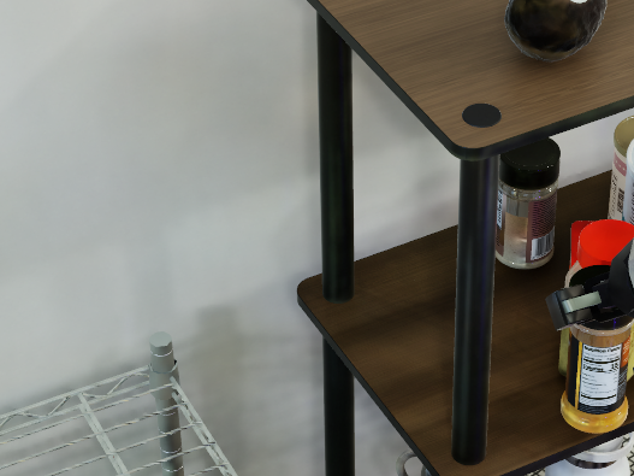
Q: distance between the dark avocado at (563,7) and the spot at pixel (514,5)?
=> 4 centimetres
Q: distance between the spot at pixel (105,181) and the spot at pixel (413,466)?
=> 60 centimetres
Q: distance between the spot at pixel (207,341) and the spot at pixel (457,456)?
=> 40 centimetres
